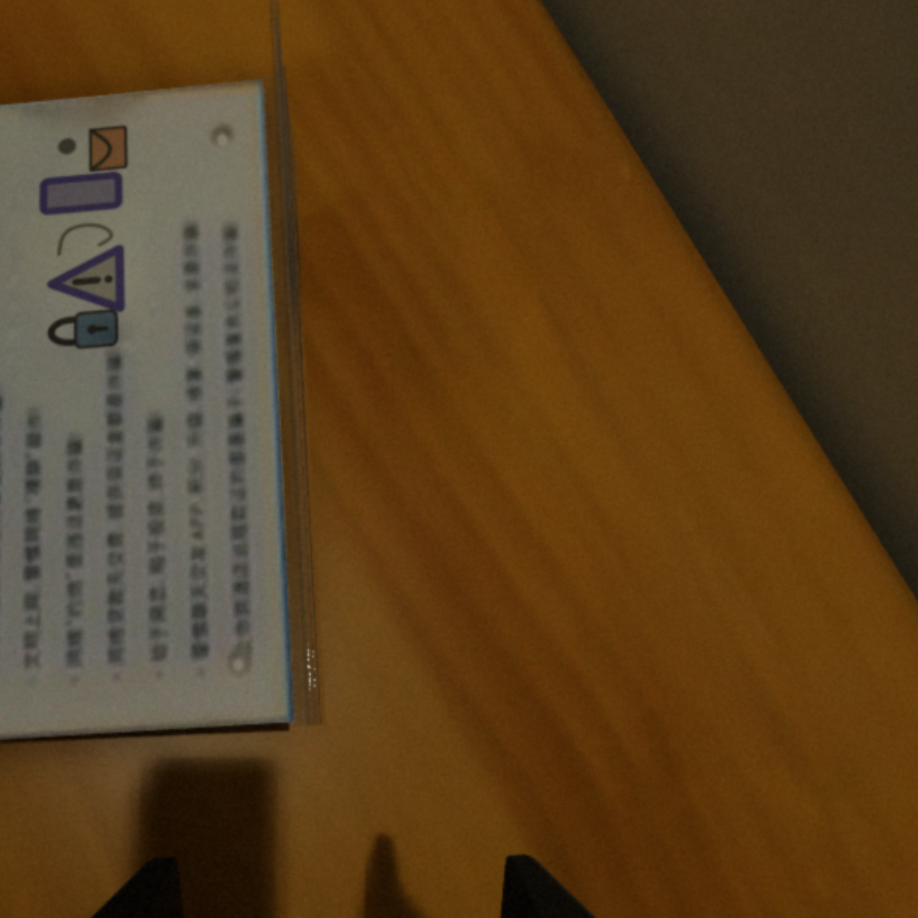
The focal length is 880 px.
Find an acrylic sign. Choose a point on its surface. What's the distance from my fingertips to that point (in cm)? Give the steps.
Where the fingertips would meet: at (341, 896), depth ≈ 10.6 cm
Acrylic sign: at (67, 451), depth ≈ 19.5 cm
Forward = object depth − fingertip depth = 19.5 − 10.6 = 8.9 cm
Right of the fingertips ≈ -6.0 cm
Down from the fingertips ≈ -6.5 cm
Straight-line distance = √(forward² + right² + down²) = √(8.9² + (-6.0)² + (-6.5)²) = 12.5 cm
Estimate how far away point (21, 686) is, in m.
0.186
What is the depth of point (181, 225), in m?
0.204
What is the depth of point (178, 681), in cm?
18.4
